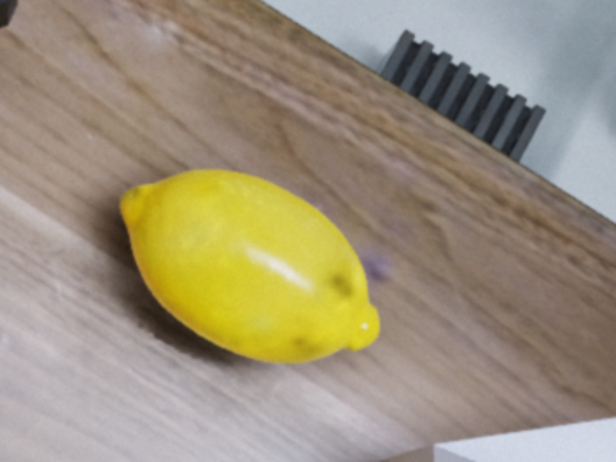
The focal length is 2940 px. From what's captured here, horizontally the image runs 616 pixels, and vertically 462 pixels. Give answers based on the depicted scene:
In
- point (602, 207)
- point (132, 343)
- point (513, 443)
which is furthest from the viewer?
point (602, 207)

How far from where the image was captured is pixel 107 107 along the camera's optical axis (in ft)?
3.406

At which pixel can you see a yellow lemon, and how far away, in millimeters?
[223, 286], 979 millimeters

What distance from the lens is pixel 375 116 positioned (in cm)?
105.6

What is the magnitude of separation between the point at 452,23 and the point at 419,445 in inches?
28.15

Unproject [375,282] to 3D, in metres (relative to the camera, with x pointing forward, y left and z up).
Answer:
(1.045, -0.024, -0.018)

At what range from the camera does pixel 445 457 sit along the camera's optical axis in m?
0.946

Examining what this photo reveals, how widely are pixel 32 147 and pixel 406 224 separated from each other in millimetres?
136

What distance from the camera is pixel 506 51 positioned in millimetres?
1725

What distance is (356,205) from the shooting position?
104.9cm

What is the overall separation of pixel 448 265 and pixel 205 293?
11.0 cm

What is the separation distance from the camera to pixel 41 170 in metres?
1.029

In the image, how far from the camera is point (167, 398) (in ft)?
3.355

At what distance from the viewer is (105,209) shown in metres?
1.031

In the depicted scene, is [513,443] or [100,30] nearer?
[513,443]

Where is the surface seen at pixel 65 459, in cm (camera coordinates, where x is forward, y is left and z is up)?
(101.2, 8.4, -7.9)

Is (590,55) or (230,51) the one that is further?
(590,55)

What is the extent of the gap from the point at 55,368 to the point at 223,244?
0.272 ft
